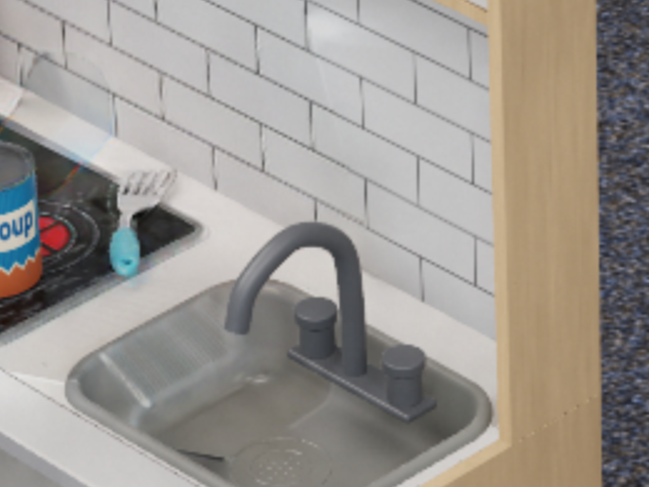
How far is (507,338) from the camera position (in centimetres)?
308.3

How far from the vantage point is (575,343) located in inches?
123.36

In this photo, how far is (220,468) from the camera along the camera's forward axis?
3.21 m

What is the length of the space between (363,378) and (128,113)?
1.127 ft

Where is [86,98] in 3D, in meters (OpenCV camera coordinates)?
(-0.164, -0.100, 3.465)

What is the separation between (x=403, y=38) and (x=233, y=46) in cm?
17.8

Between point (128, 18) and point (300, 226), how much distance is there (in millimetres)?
342

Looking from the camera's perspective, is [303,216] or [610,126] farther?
[610,126]

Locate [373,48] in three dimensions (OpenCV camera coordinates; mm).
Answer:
(31, -124, 3197)

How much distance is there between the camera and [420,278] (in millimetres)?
3259

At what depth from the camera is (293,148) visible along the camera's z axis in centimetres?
330.6

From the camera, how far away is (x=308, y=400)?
3.27m

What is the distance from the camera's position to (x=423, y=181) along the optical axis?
321.5 centimetres

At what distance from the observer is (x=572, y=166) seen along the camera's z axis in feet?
10.05

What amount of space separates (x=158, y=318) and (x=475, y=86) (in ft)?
0.91
